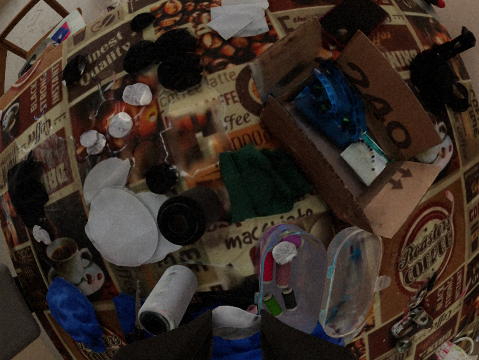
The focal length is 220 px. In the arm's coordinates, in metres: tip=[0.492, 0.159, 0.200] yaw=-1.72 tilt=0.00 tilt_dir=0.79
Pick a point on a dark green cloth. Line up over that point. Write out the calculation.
Dark green cloth: at (272, 180)
Spot straight below the gripper: (238, 244)
Offset right in the picture ≈ 0.041 m
Offset up in the picture ≈ 0.080 m
Picture right, in the arm's axes = (cos(yaw), sin(yaw)) = (cos(-1.72), sin(-1.72)) = (-0.149, -0.989)
Picture up, in the arm's axes = (-sin(yaw), cos(yaw)) = (0.989, -0.149)
Move = offset right × picture right + offset up × picture up = 0.041 × (-0.149, -0.989) + 0.080 × (0.989, -0.149) = (0.073, -0.052) m
New position = tip + move = (0.492, 0.159) + (0.073, -0.052) = (0.565, 0.107) m
Length of the move = √(0.073² + (-0.052)²) = 0.090 m
Lined up before the move (within 0.02 m)? 0.090 ≥ 0.02, so no
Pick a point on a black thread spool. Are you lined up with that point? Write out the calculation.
Black thread spool: at (174, 217)
Spot straight below the gripper: (238, 244)
Offset right in the picture ≈ -0.060 m
Offset up in the picture ≈ 0.048 m
Picture right, in the arm's axes = (cos(yaw), sin(yaw)) = (cos(-1.72), sin(-1.72)) = (-0.149, -0.989)
Picture up, in the arm's axes = (-sin(yaw), cos(yaw)) = (0.989, -0.149)
Move = offset right × picture right + offset up × picture up = -0.060 × (-0.149, -0.989) + 0.048 × (0.989, -0.149) = (0.056, 0.052) m
New position = tip + move = (0.492, 0.159) + (0.056, 0.052) = (0.548, 0.211) m
Length of the move = √(0.056² + 0.052²) = 0.076 m
Lined up (within 0.02 m)? 0.076 ≥ 0.02, so no
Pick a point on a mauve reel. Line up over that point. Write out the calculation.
Mauve reel: at (282, 269)
Spot straight below the gripper: (238, 244)
Offset right in the picture ≈ 0.053 m
Offset up in the picture ≈ -0.027 m
Picture right, in the arm's axes = (cos(yaw), sin(yaw)) = (cos(-1.72), sin(-1.72)) = (-0.149, -0.989)
Picture up, in the arm's axes = (-sin(yaw), cos(yaw)) = (0.989, -0.149)
Move = offset right × picture right + offset up × picture up = 0.053 × (-0.149, -0.989) + (-0.027) × (0.989, -0.149) = (-0.035, -0.048) m
New position = tip + move = (0.492, 0.159) + (-0.035, -0.048) = (0.457, 0.111) m
Length of the move = √((-0.035)² + (-0.048)²) = 0.059 m
Lined up before the move (within 0.02 m)? 0.059 ≥ 0.02, so no
